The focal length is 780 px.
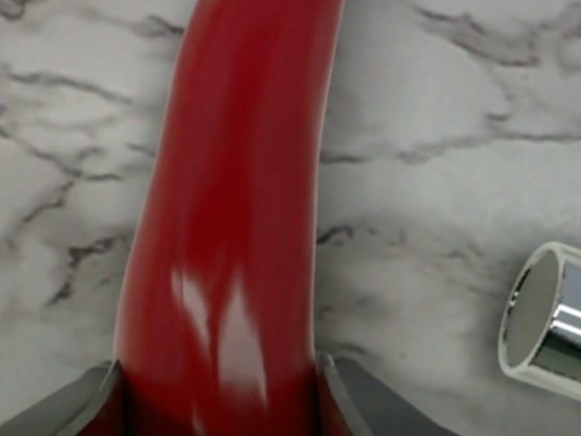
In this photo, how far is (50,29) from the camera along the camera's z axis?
0.432 feet

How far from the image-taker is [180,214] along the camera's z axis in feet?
0.328

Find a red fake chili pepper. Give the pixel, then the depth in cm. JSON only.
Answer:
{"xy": [250, 350], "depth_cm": 9.6}

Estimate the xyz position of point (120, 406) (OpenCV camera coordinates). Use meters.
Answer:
(-0.022, 0.025, 0.101)

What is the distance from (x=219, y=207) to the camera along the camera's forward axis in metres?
0.099

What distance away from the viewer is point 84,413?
0.273 feet

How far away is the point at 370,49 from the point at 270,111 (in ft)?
0.124

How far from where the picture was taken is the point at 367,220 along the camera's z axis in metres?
0.133

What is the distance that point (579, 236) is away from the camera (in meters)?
0.134

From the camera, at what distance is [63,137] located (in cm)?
13.1

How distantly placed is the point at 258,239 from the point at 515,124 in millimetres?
58

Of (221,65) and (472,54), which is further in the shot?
(472,54)

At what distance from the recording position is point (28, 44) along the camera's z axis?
0.431 feet

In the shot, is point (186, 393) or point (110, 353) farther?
point (110, 353)

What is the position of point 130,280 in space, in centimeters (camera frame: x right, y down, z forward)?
(-2.1, 0.8, 10.4)

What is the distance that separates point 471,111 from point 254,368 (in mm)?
63
